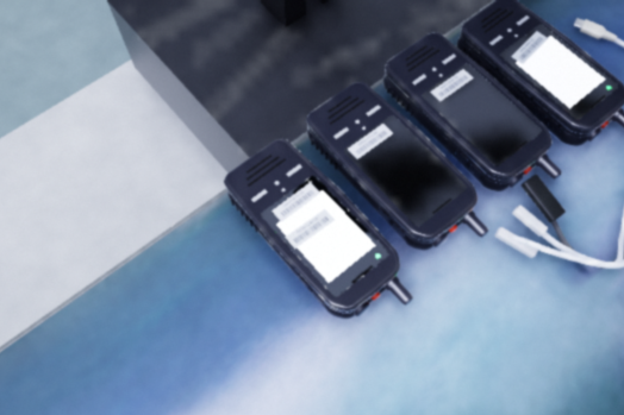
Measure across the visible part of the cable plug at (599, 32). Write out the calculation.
Real size ≈ 3.3 cm
Opposite edges: (575, 22), (615, 39)
Size in the image = √((615 − 575)² + (39 − 22)²) = 43 px
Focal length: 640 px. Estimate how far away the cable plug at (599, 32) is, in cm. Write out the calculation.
Depth = focal length × real size ÷ size in the image = 640 × 3.3 ÷ 43 = 49.1 cm
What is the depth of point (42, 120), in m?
1.444
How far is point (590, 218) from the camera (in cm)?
44.0
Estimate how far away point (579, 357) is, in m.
0.400
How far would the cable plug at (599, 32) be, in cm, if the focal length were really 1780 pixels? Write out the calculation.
Depth = focal length × real size ÷ size in the image = 1780 × 3.3 ÷ 43 = 136.6 cm
